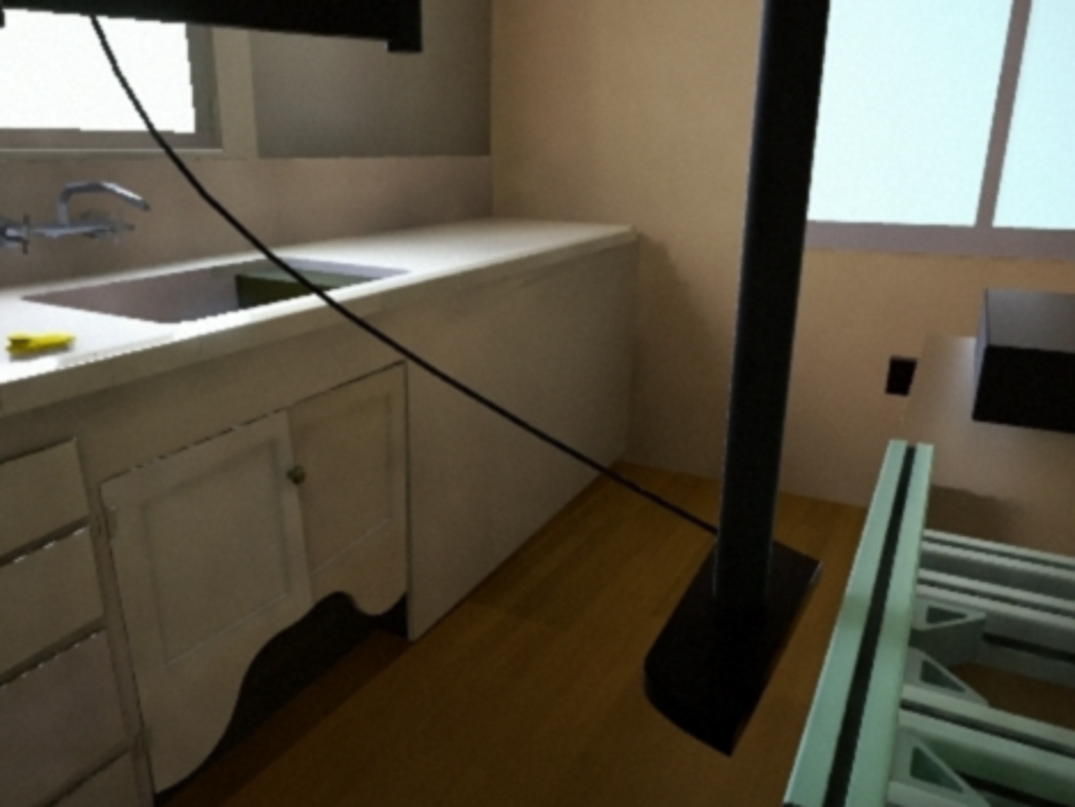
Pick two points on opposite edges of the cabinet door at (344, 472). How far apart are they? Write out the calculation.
Real size ≈ 45.7 cm
Opposite edges: (344, 383), (344, 593)
Size in the image = 593 − 383 = 210 px
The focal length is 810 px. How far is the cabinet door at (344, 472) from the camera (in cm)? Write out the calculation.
Distance = focal length × real size / size in the image = 810 × 45.7 / 210 = 176.3 cm
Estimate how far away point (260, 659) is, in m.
1.584
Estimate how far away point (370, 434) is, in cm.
171.4
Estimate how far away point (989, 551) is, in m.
0.545
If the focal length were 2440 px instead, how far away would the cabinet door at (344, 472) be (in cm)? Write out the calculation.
Distance = focal length × real size / size in the image = 2440 × 45.7 / 210 = 531.0 cm
